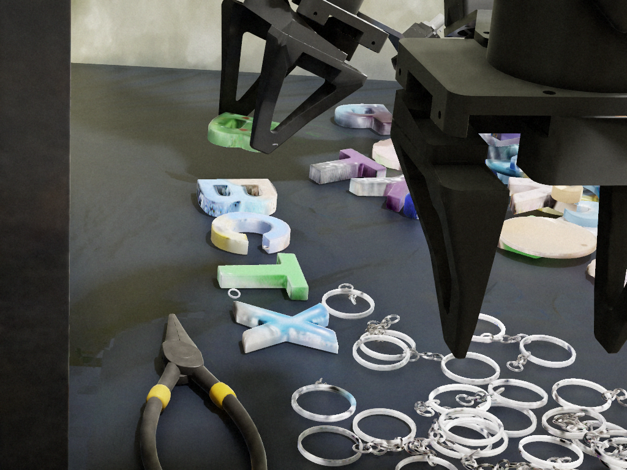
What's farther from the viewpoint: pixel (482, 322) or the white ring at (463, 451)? I'd go with pixel (482, 322).
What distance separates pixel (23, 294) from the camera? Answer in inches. About 15.5 in.
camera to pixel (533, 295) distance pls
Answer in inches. About 27.5 in.
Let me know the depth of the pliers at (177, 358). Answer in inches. The depth is 22.9 in.
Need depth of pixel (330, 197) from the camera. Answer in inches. Around 31.8 in.
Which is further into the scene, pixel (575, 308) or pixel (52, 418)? Pixel (575, 308) is the more distant one.
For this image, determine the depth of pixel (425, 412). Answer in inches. I'd estimate 22.6 in.
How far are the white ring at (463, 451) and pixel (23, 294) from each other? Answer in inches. Best guess: 8.8 in.
